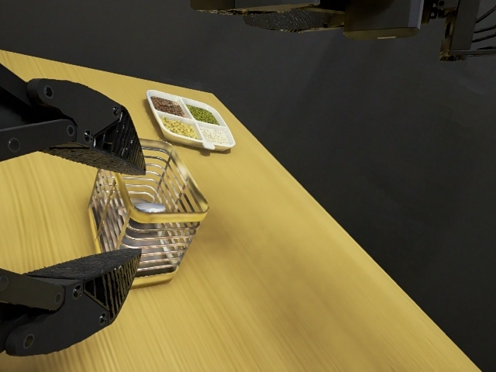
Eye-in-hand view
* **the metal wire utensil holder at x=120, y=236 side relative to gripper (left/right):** Left
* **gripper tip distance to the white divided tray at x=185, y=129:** 41.0 cm
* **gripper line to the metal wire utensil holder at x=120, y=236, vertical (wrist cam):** 2.1 cm down
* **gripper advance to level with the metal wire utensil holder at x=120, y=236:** 6.1 cm
